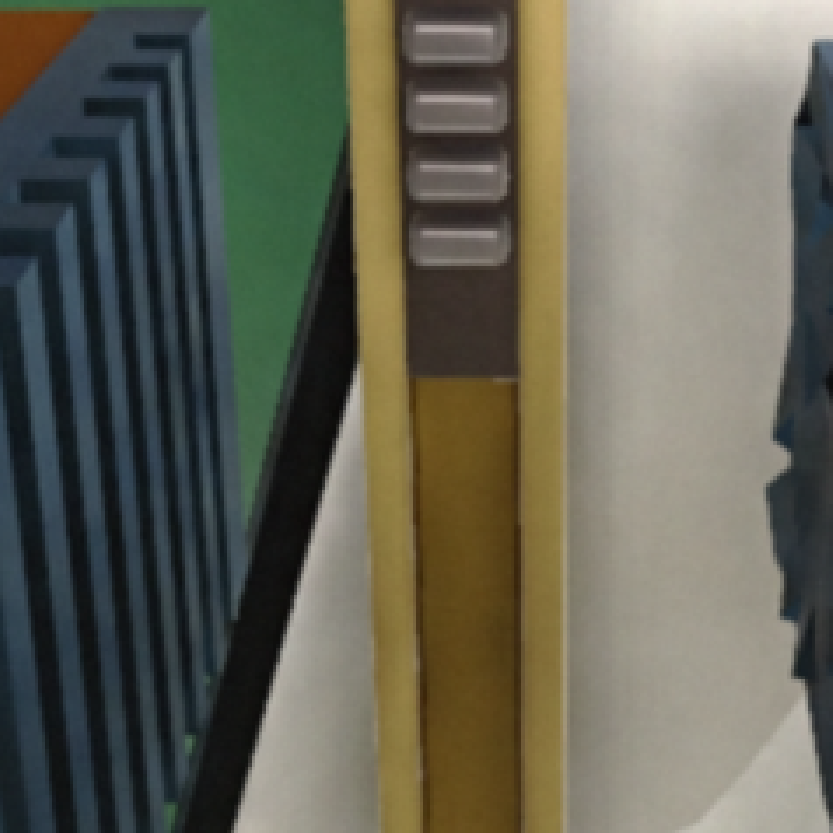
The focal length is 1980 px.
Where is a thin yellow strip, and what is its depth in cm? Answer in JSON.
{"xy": [477, 712], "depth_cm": 11.1}
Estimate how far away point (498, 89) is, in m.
0.09
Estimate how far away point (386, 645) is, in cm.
10.7
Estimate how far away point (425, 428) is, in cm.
10.4
